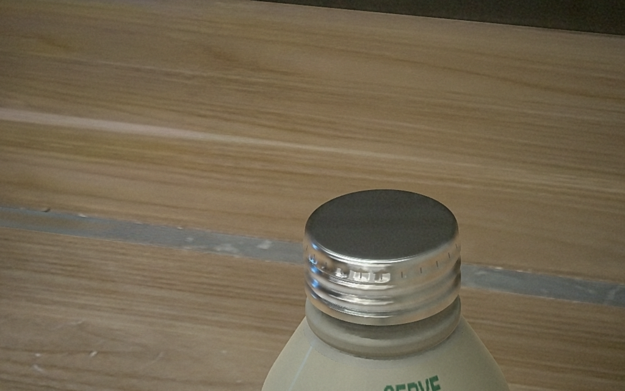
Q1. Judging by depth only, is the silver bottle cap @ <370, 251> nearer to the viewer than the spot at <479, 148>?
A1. yes

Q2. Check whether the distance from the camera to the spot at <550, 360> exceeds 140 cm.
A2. no

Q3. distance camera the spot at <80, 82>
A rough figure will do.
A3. about 97 cm

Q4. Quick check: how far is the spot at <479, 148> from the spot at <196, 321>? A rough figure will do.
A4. about 20 cm

